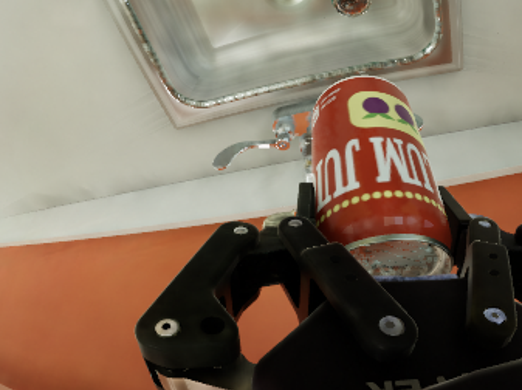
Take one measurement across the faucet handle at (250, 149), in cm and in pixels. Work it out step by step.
Actual span ≈ 11.9 cm
Edge pixels: (212, 161), (289, 137)
Apparent span = √((289 − 212)² + (161 − 137)²) = 81 px
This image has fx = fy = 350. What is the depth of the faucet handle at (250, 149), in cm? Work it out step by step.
Distance from the camera = focal length × actual span ÷ apparent span = 350 × 11.9 ÷ 81 = 51.4 cm
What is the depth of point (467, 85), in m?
0.51
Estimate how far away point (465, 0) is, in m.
0.41
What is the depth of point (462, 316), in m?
0.08
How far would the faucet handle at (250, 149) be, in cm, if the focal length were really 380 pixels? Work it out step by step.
Distance from the camera = focal length × actual span ÷ apparent span = 380 × 11.9 ÷ 81 = 55.8 cm
